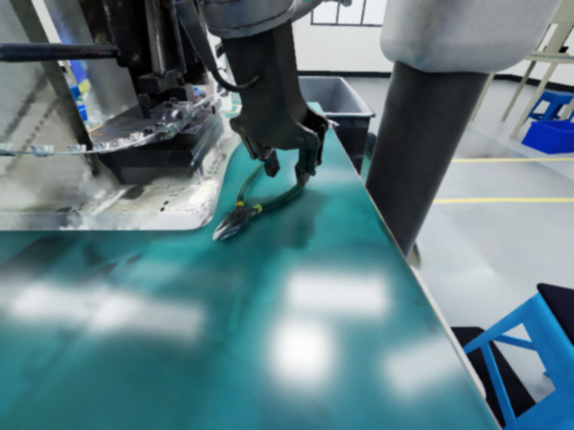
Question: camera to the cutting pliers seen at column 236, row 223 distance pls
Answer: It's roughly 0.242 m from the lens.

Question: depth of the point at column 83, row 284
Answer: It's about 0.192 m away.

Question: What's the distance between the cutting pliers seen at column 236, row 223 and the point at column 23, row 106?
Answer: Estimated: 0.193 m.

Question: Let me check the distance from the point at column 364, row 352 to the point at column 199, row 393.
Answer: That's roughly 0.100 m.

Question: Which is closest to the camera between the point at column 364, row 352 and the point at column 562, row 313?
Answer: The point at column 364, row 352, it seems.

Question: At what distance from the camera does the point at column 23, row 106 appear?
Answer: I'd say 0.197 m.

